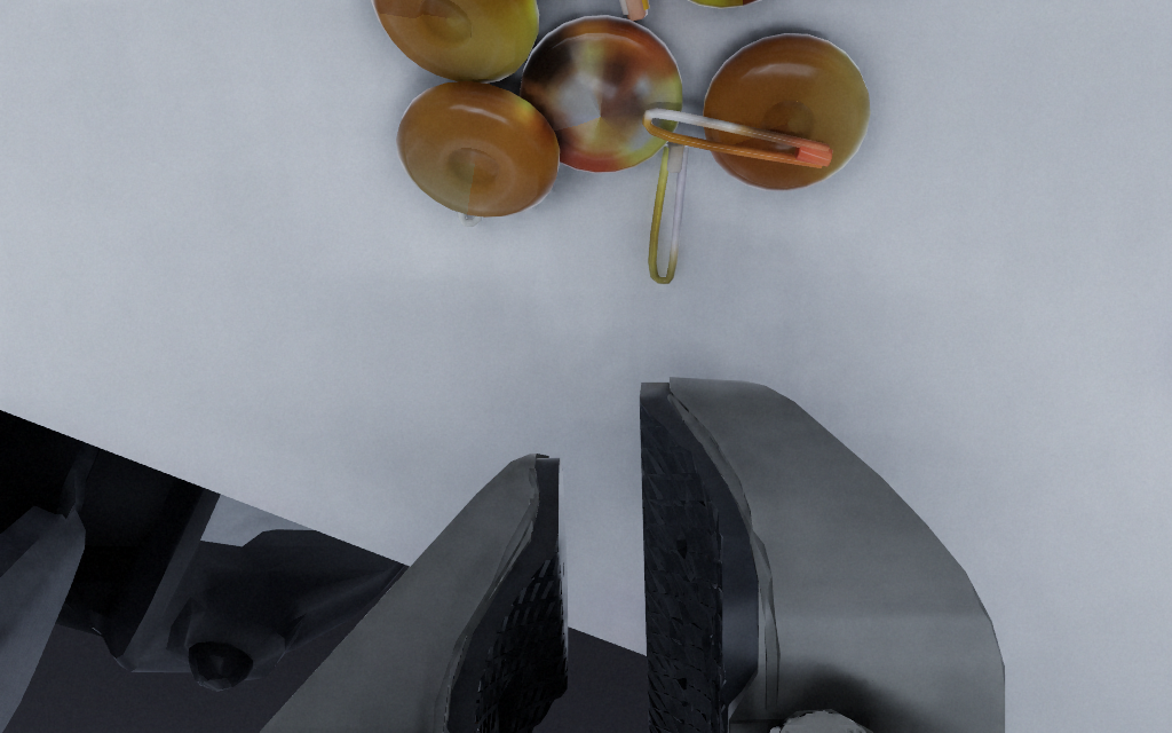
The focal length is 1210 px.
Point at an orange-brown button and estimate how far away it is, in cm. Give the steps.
Location: (509, 170)
Edge pixels: (400, 123), (557, 175)
Size in the image = √((557 − 400)² + (175 − 123)²) = 165 px
Actual size ≈ 1.9 cm
Distance from the camera = focal length × actual size / size in the image = 1210 × 1.9 / 165 = 13.9 cm
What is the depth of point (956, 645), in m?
0.08
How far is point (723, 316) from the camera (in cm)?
16.9
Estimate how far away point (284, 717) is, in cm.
9.9
